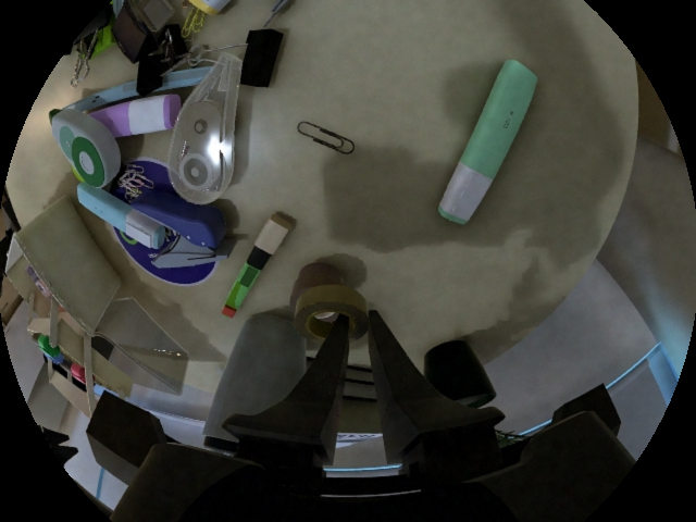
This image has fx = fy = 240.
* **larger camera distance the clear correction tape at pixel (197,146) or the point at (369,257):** point at (369,257)
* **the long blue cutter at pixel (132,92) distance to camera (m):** 0.083
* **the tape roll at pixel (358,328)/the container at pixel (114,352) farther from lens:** container
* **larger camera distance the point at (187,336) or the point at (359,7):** point at (187,336)
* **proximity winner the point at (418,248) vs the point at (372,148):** point at (372,148)
